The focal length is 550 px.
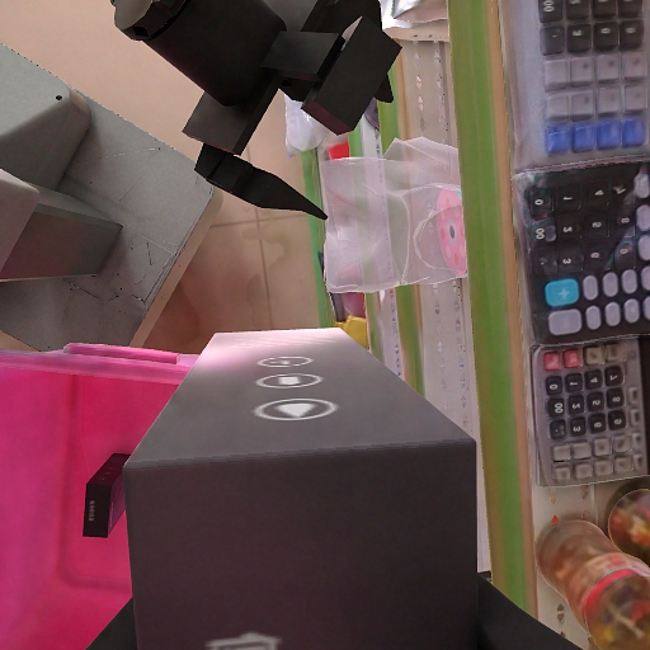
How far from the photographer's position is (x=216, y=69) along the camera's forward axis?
11.11 inches

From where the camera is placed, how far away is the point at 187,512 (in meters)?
0.065

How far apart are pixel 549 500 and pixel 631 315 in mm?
153

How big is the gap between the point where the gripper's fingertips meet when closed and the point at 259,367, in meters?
0.041

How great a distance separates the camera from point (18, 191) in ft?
2.015

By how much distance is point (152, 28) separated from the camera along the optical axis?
0.258m

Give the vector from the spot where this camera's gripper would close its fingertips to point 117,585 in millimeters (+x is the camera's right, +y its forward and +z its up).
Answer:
(-379, 907, -435)

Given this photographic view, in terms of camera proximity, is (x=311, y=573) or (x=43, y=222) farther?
(x=43, y=222)

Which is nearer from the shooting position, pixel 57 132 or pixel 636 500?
pixel 636 500

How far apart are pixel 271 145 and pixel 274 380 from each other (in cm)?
135.3

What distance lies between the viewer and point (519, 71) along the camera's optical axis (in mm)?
369

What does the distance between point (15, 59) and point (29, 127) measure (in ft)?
0.461

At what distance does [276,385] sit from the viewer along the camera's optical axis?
0.334 ft

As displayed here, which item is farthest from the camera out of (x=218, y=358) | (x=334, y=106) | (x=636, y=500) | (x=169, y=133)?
(x=169, y=133)

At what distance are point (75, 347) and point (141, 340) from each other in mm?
614

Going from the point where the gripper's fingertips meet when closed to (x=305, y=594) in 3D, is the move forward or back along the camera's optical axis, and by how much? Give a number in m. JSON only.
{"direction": "back", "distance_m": 0.041}

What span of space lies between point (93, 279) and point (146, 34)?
948mm

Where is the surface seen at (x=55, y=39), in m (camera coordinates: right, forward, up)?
(-0.640, 1.301, 0.676)

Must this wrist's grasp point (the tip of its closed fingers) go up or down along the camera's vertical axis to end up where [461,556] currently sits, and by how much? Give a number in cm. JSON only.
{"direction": "up", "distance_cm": 1.8}

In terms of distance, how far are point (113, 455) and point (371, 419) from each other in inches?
39.46

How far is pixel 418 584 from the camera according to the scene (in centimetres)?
6.9

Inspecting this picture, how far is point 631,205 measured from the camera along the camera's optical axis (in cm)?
38.1

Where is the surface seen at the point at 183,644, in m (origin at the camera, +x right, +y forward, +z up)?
(-0.017, 0.066, -0.039)

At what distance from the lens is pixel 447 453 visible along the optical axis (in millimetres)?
67

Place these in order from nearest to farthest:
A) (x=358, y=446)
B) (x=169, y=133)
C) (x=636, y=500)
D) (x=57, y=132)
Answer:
(x=358, y=446), (x=636, y=500), (x=57, y=132), (x=169, y=133)

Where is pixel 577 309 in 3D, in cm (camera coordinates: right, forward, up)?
(17.9, 38.9, 1.1)

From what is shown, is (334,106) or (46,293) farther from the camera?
(46,293)
